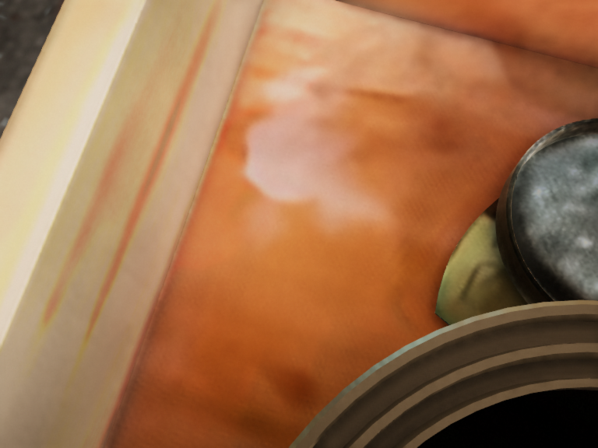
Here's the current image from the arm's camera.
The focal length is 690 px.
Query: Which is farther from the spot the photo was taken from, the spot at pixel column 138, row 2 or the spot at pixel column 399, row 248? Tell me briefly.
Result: Probably the spot at pixel column 399, row 248.
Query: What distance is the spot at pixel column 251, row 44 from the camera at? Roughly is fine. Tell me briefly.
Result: Maybe 31 cm.
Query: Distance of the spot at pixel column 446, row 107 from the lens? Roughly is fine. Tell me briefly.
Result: Estimated at 30 cm.
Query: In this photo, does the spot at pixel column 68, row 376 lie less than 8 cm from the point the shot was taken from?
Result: No.
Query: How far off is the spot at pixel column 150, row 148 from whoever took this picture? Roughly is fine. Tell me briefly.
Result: 21 cm.
